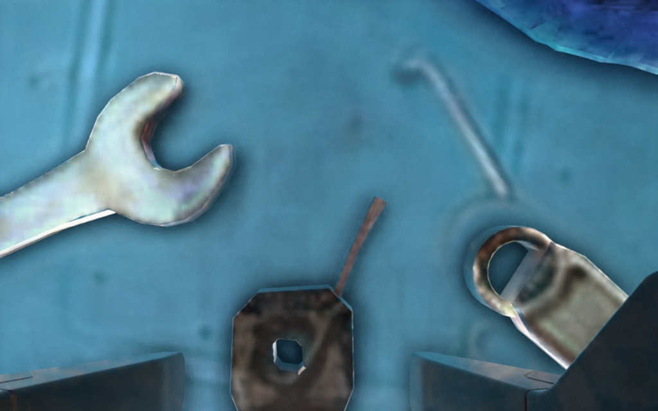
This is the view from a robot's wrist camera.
Would you say the surface at column 26, row 12 is less than 40 millimetres from the gripper's fingertips?
A. No B. Yes
=> A.
Along the line the hand is pointing, how far ahead of the fingertips does the surface at column 425, row 232 lie?
=> 7 millimetres
From the wrist camera, does the surface at column 425, row 232 show up left or right of the gripper?
A. right B. left
=> A.
Is the gripper to the left of the surface at column 29, row 309 in the image?
A. No B. Yes
=> A.
camera view, up or down, to get the fingers pointed at the surface at column 29, row 309
A. up B. down
=> A.
Relative to the claw's center line in the wrist camera, how far up or down is the surface at column 425, row 232?
A. up by 31 millimetres B. down by 31 millimetres
=> A.
